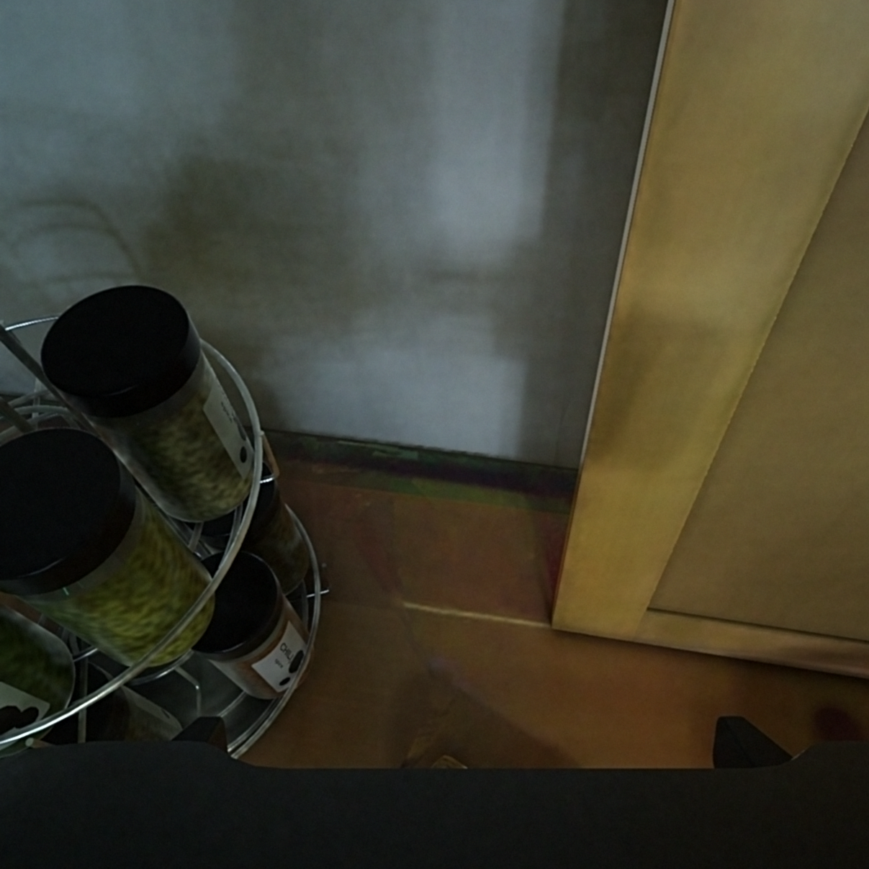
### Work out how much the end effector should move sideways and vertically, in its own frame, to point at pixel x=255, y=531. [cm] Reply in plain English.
To center pixel x=255, y=531 on the tool axis, the gripper moves 9.6 cm left and 5.9 cm down.

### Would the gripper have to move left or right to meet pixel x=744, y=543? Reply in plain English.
Relative to the gripper, pixel x=744, y=543 is on the right.

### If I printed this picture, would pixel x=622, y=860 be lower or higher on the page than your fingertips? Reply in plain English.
In the picture, pixel x=622, y=860 appears lower than the fingertips.

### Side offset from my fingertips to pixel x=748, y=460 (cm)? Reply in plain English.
In the left-right direction, pixel x=748, y=460 is displaced from the claw by 10.1 cm right.

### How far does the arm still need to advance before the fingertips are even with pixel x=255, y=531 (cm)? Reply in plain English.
Counting only the direction the gripper points, pixel x=255, y=531 is ahead of the jaw tips by 19.3 cm.

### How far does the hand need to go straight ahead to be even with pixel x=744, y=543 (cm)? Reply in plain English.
Looking down the gripper's axis, the fingertips are behind pixel x=744, y=543 by 16.4 cm.

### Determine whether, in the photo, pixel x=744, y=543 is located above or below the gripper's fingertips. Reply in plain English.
In the photo, pixel x=744, y=543 is above the gripper's fingertips.

